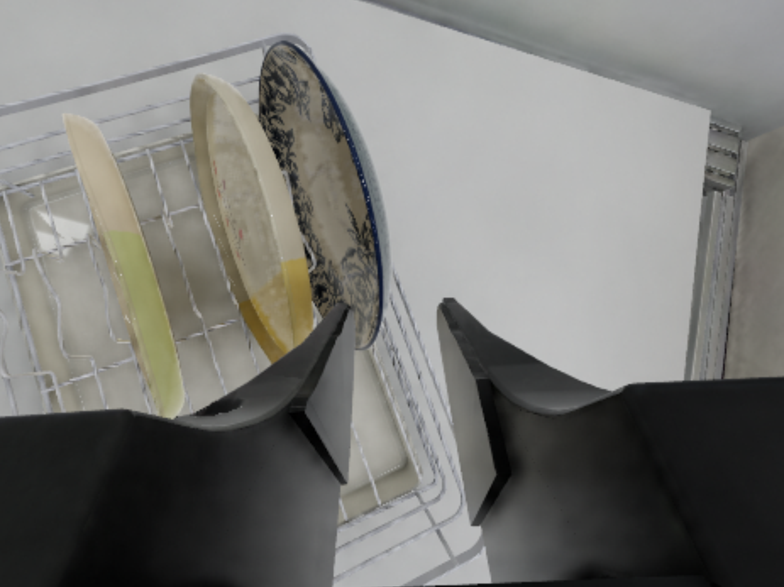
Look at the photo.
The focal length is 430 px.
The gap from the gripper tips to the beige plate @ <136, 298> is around 141 millimetres.
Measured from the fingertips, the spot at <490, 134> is 408 millimetres away.
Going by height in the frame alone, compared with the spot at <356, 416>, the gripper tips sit higher.
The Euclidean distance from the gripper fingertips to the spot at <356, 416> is 322 millimetres.
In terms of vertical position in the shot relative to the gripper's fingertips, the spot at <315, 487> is further down.
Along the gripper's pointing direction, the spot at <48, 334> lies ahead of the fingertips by 124 millimetres.
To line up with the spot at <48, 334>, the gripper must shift left.
